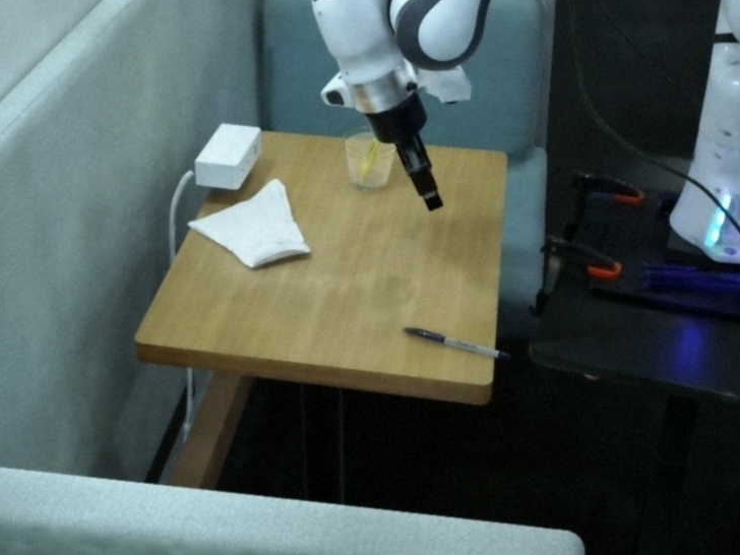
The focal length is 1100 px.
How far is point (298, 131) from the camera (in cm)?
248.5
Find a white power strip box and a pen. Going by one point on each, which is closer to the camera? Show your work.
White power strip box: at (221, 158), depth ≈ 173.4 cm
Pen: at (461, 344), depth ≈ 144.8 cm
Depths: 144.8 < 173.4
Answer: pen
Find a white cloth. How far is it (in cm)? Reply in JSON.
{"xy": [257, 218], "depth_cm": 172.6}
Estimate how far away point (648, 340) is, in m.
1.372
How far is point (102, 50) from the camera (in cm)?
155.2
